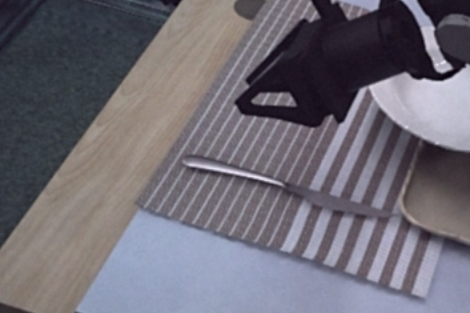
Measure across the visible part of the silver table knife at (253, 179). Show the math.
Physical span ≈ 21.5 cm
Opposite edges: (183, 158), (384, 218)
Span in the image = √((384 − 183)² + (218 − 158)²) = 210 px
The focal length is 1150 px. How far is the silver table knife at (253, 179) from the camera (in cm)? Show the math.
Depth = focal length × physical span ÷ span in the image = 1150 × 21.5 ÷ 210 = 117.7 cm
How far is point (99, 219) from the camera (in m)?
1.138
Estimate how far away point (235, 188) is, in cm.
117.1
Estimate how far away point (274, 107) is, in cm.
98.9
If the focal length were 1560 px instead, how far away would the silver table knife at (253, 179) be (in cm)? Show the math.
Depth = focal length × physical span ÷ span in the image = 1560 × 21.5 ÷ 210 = 159.7 cm
